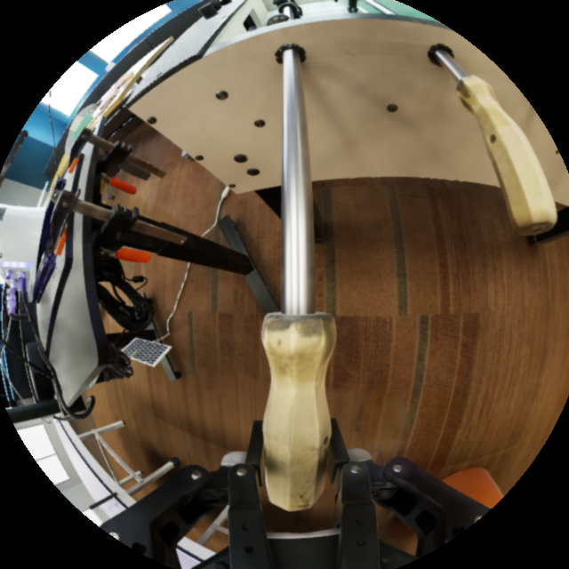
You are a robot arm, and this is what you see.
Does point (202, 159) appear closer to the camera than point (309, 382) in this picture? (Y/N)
N
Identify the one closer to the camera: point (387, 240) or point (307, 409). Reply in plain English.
Point (307, 409), it seems.
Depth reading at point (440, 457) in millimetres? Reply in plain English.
Roughly 620 mm from the viewpoint.
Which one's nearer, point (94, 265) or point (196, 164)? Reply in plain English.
That's point (94, 265).
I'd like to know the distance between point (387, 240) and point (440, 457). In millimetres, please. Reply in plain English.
It's about 1192 mm.
